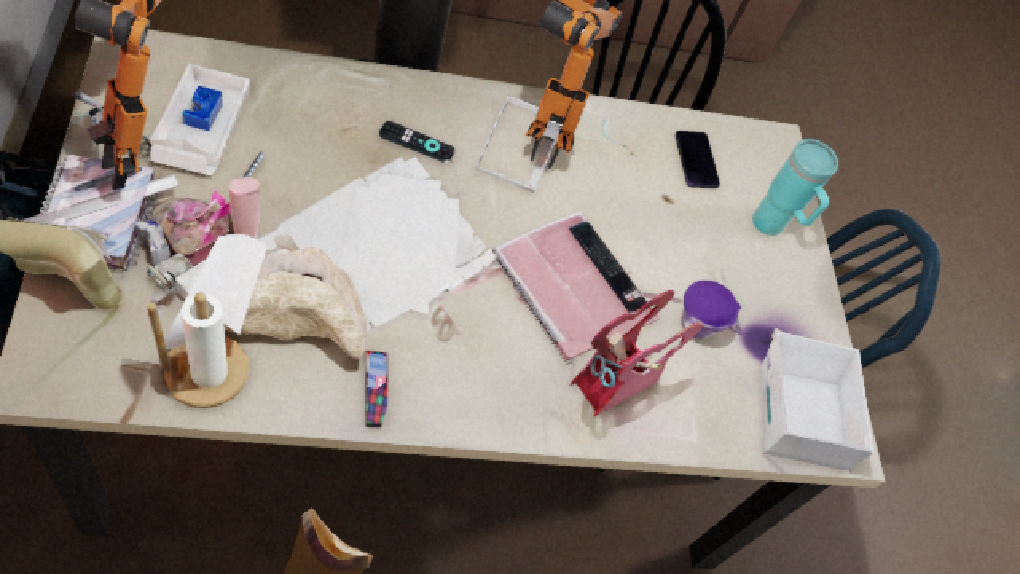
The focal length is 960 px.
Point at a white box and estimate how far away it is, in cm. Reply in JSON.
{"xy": [211, 144], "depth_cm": 191.2}
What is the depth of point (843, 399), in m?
1.885
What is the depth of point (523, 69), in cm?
329.1
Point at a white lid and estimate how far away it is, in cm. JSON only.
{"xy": [539, 172], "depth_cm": 205.3}
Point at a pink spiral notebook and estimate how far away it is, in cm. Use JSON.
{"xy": [549, 254], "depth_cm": 193.3}
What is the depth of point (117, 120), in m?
1.583
